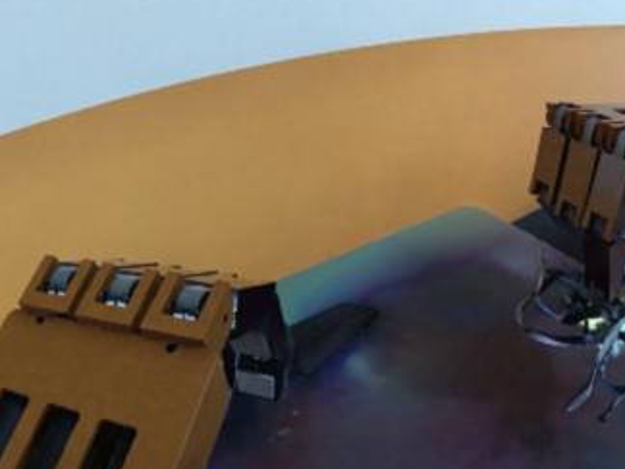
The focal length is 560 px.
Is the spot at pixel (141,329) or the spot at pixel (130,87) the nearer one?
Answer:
the spot at pixel (141,329)
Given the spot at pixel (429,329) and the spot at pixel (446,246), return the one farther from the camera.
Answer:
the spot at pixel (446,246)
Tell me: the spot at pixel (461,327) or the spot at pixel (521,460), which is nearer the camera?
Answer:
the spot at pixel (521,460)
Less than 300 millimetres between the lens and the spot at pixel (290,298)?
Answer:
no
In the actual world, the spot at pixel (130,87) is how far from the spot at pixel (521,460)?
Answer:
509 millimetres
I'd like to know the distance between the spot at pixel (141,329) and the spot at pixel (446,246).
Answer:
610 millimetres
